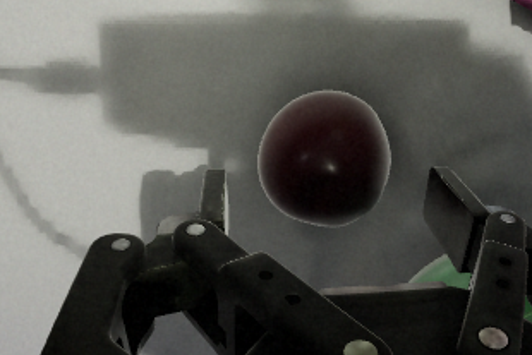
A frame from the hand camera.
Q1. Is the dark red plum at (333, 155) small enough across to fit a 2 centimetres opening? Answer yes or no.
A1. No.

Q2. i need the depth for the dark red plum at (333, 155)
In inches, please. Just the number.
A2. 6.1

